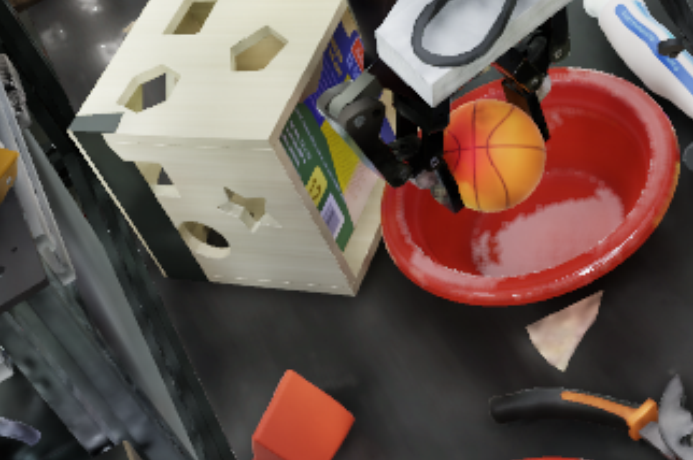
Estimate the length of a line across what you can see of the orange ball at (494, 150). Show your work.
True size: about 5.9 cm
Endpoints: (472, 101), (518, 204)
Apparent size = sqrt((518 - 472)^2 + (204 - 101)^2) = 113 px
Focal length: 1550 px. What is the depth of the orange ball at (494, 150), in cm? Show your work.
Distance = focal length * true size / apparent size = 1550 * 5.9 / 113 = 80.9 cm
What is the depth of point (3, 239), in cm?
95.8
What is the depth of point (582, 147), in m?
0.936
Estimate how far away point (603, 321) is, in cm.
85.6
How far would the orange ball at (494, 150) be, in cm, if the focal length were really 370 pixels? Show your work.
Distance = focal length * true size / apparent size = 370 * 5.9 / 113 = 19.3 cm
